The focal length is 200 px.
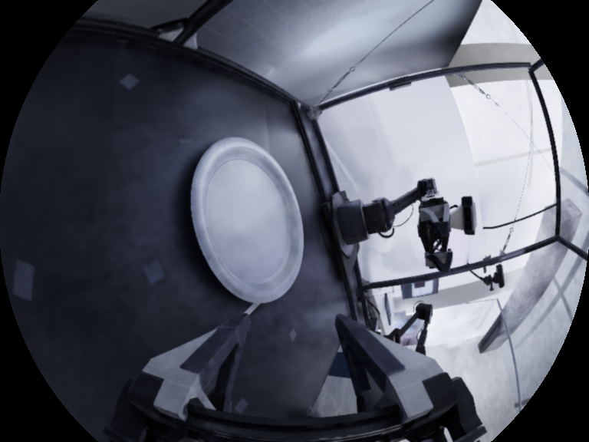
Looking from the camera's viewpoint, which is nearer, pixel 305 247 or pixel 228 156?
pixel 228 156

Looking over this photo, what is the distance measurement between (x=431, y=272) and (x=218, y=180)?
80.9 cm

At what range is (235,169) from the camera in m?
0.30

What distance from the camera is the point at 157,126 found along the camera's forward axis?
186mm

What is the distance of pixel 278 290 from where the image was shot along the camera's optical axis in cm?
30.9

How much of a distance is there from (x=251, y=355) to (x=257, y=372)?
0.106 ft

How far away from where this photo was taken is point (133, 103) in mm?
155

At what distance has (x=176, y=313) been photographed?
0.17 meters

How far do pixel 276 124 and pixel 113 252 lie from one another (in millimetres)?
433

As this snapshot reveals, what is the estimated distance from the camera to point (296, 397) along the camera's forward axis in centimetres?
29.5

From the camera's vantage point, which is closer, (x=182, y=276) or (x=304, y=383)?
(x=182, y=276)

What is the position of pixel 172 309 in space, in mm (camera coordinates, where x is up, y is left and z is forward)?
(-91, 125, 169)

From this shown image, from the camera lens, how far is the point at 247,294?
246mm

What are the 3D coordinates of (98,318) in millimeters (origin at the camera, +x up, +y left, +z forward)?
(-82, 165, 100)

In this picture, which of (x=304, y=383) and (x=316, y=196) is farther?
(x=316, y=196)

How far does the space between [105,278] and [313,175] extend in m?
0.56

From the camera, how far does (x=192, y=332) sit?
18.1 centimetres
